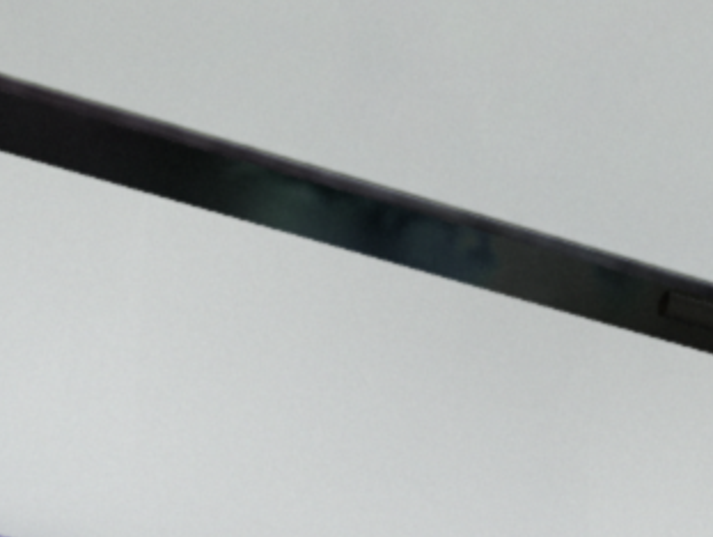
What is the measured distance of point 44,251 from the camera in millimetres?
362

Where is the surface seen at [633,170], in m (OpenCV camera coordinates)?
(0.073, -0.026, 0.411)

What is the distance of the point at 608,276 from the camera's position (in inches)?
20.59

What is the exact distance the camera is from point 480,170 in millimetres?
398

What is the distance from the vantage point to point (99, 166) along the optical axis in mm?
485

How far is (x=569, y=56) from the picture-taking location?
41.5cm

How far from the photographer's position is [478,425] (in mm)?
379

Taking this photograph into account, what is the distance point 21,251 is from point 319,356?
74mm

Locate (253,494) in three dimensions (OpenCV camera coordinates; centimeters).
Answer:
(-2.3, 5.1, 35.9)

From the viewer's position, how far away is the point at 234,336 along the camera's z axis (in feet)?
1.210

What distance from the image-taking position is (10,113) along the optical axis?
1.581 ft

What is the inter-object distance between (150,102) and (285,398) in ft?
0.260

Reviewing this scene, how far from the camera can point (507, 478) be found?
377 millimetres

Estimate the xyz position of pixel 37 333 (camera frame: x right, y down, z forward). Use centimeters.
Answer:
(-7.2, 1.5, 35.6)
